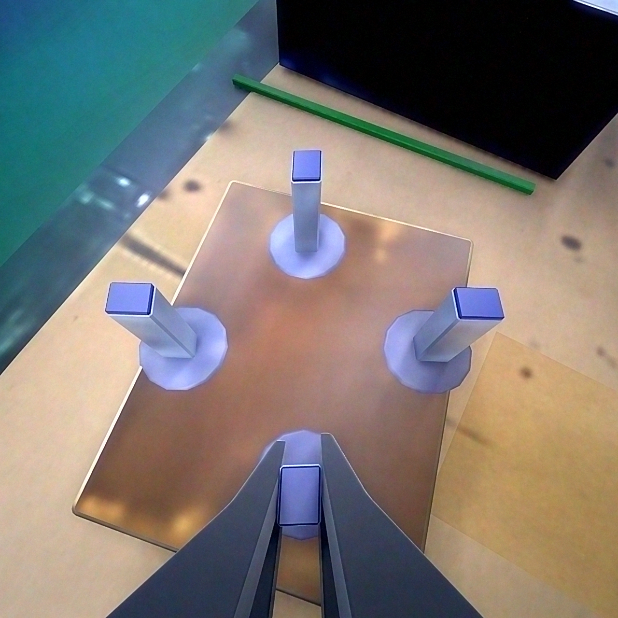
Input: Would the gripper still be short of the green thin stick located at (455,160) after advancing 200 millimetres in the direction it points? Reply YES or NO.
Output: NO
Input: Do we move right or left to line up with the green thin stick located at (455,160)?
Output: right
